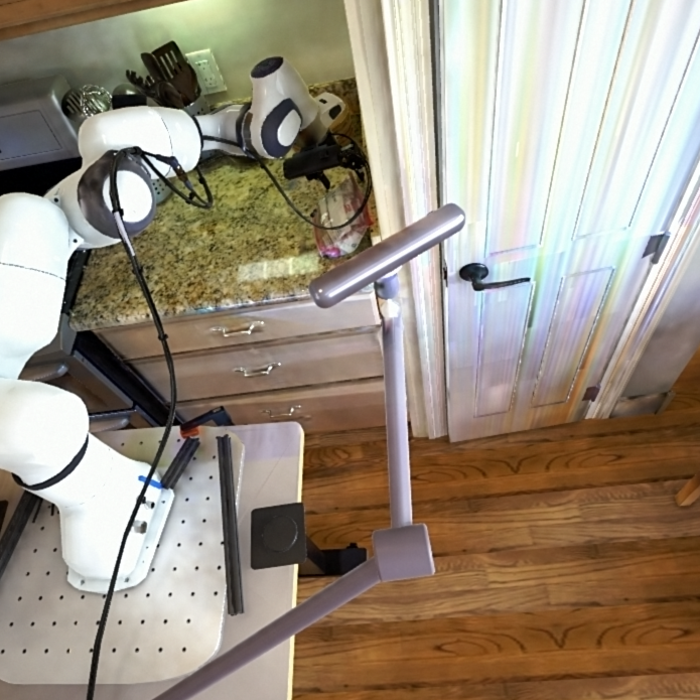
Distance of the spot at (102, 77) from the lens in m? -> In camera coordinates, the spot at (102, 77) has a depth of 1.41 m.
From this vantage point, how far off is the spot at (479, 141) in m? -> From the viewpoint of this photo, the spot at (479, 141) is 0.87 m away.
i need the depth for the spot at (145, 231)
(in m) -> The spot at (145, 231) lies at roughly 1.38 m from the camera.
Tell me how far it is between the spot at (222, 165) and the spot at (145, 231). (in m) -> The distance separating the spot at (222, 165) and the spot at (145, 231) is roughly 0.29 m.
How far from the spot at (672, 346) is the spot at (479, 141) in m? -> The real-world distance between the spot at (479, 141) and the spot at (672, 346) is approximately 0.99 m.
